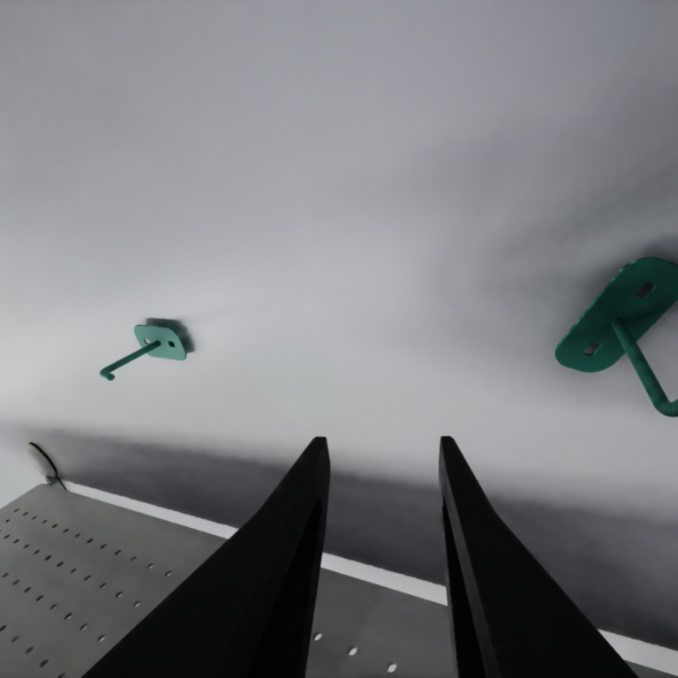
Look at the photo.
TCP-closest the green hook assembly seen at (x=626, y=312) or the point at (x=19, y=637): green hook assembly seen at (x=626, y=312)
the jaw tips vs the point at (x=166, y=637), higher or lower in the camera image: higher
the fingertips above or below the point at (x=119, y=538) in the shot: above
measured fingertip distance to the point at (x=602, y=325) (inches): 3.1
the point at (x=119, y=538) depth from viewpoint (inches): 15.9
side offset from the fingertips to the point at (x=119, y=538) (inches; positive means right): -9.8
